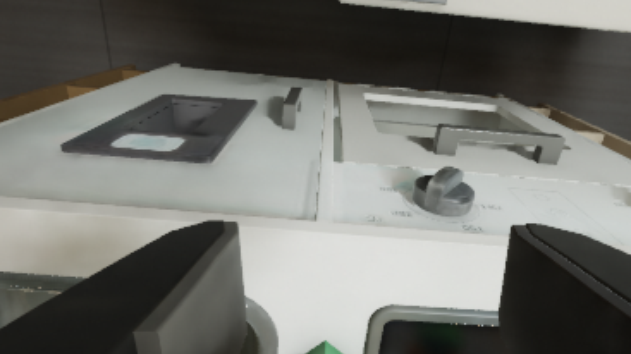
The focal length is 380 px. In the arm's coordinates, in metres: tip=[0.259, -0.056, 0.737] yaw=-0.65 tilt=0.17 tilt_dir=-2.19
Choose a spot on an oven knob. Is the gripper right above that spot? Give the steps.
Oven knob: pixel (444, 198)
Going straight down, the gripper lands at: (337, 38)
Error right in the image ≈ 0.062 m
Error up in the image ≈ -0.060 m
Image right, in the arm's axes = (cos(yaw), sin(yaw)) = (cos(-0.65), sin(-0.65)) = (0.796, -0.605)
Image up, in the arm's axes = (-sin(yaw), cos(yaw)) = (0.605, 0.796)
Move = error right · image right + error up · image up = 0.062 · (0.796, -0.605) + (-0.060) · (0.605, 0.796) = (0.013, -0.085) m
New position = tip + move = (0.259, -0.056) + (0.013, -0.085) = (0.272, -0.141) m
Length of the move = √(0.013² + (-0.085)²) = 0.086 m
Lined up (within 0.02 m)? 0.086 ≥ 0.02, so no
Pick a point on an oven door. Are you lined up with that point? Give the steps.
Oven door: pixel (542, 150)
Going straight down, the gripper lands at: (337, 38)
Error right in the image ≈ 0.187 m
Error up in the image ≈ -0.071 m
Image right, in the arm's axes = (cos(yaw), sin(yaw)) = (cos(-0.65), sin(-0.65)) = (0.796, -0.605)
Image up, in the arm's axes = (-sin(yaw), cos(yaw)) = (0.605, 0.796)
Move = error right · image right + error up · image up = 0.187 · (0.796, -0.605) + (-0.071) · (0.605, 0.796) = (0.106, -0.170) m
New position = tip + move = (0.259, -0.056) + (0.106, -0.170) = (0.365, -0.226) m
Length of the move = √(0.106² + (-0.170)²) = 0.200 m
Lined up (within 0.02 m)? 0.200 ≥ 0.02, so no
